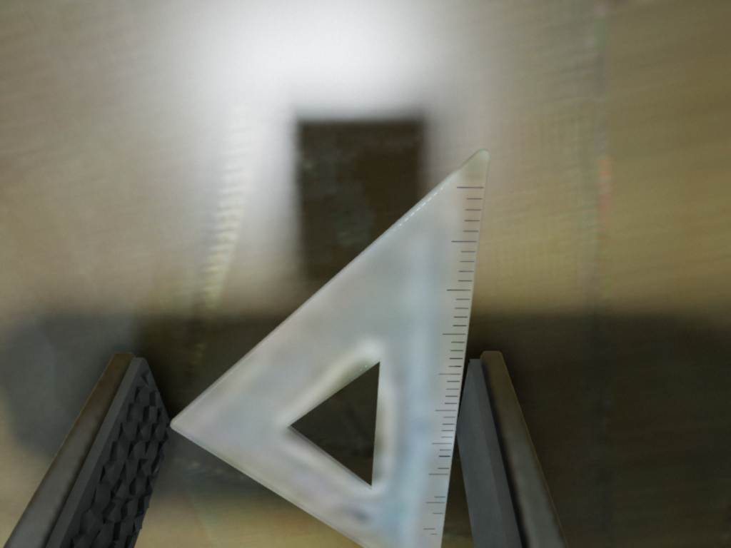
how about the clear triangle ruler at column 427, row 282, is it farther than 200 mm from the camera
nope

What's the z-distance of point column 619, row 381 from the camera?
roughly 112 mm

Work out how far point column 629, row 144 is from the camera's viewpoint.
roughly 87 mm

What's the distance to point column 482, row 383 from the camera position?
roughly 97 mm

